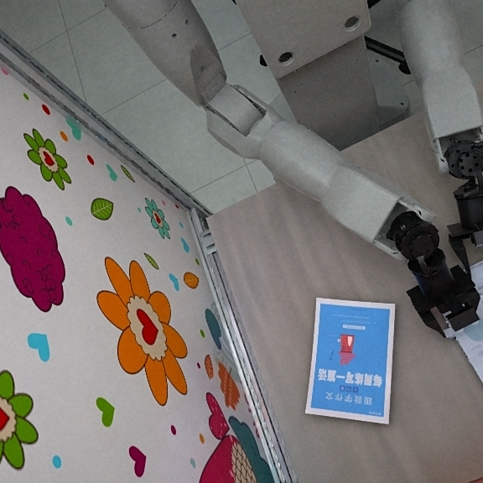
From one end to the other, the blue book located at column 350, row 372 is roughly 22.3 centimetres.
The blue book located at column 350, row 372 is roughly 15.5 centimetres across.
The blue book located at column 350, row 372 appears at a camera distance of 99.9 centimetres.
